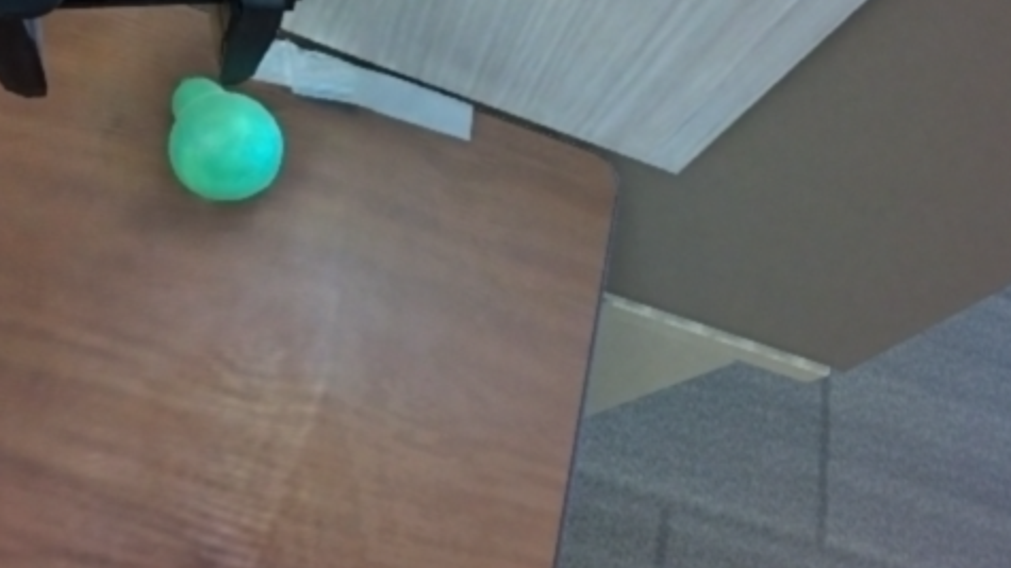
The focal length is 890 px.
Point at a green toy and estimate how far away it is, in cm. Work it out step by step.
Location: (228, 147)
Edge pixels: (170, 139), (280, 139)
Apparent span = 280 - 170 = 110 px
True span ≈ 3.9 cm
Depth = focal length · true span / apparent span = 890 · 3.9 / 110 = 31.6 cm
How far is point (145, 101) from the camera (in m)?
0.353
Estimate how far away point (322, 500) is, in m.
0.318
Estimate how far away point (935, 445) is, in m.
1.354
